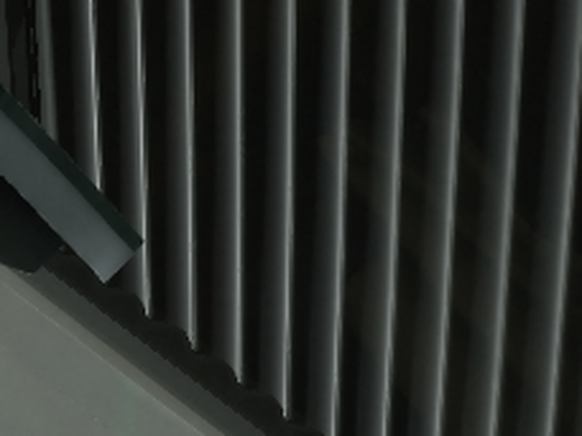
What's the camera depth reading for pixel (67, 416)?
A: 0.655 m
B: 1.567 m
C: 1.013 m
A: 0.655 m
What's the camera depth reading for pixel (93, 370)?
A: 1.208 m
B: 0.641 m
B: 0.641 m
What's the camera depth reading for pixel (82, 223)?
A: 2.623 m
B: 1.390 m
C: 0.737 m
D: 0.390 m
D: 0.390 m
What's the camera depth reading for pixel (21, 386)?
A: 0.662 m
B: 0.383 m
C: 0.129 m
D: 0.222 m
A: 0.662 m
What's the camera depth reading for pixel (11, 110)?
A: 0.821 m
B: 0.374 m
B: 0.374 m
